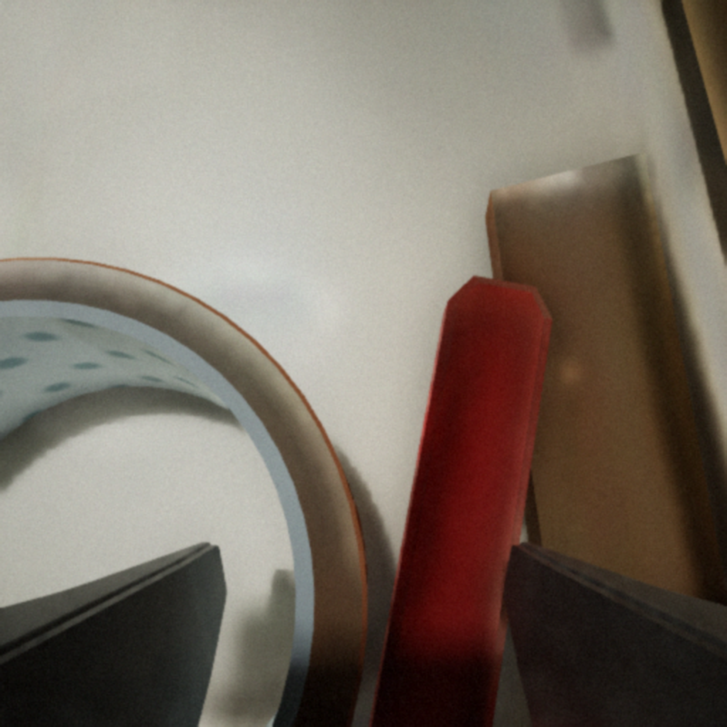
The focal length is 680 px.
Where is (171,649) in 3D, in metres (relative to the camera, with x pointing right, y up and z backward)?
(-0.022, -0.033, -0.078)

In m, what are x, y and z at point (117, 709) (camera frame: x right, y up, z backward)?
(-0.023, -0.032, -0.063)

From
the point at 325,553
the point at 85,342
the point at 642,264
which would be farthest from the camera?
the point at 642,264

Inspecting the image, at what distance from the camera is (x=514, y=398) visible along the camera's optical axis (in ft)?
0.42

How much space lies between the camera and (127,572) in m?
0.07

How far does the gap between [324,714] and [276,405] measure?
0.04 m

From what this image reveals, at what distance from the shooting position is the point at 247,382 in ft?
0.32

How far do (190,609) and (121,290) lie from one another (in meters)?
0.05

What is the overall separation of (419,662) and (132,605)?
69 millimetres

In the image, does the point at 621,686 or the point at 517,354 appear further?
the point at 517,354

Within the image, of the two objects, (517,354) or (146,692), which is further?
(517,354)

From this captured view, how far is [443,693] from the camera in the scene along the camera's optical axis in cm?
11.8

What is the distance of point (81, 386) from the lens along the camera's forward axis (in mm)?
145

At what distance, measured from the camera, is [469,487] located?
125 mm

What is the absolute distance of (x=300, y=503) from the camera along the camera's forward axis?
94mm

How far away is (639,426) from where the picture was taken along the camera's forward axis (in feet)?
0.43

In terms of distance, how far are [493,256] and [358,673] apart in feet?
0.31
